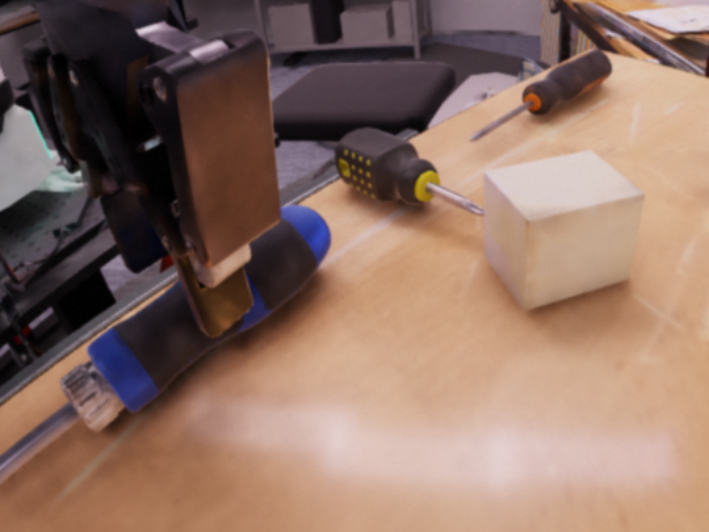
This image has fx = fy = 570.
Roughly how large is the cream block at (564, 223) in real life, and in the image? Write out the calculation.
True span ≈ 5.9 cm
Edge pixels: (551, 157), (578, 294)
Apparent span = sqrt((578 - 551)^2 + (294 - 157)^2) = 140 px
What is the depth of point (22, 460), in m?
0.167
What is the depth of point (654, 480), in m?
0.166
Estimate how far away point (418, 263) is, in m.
0.257
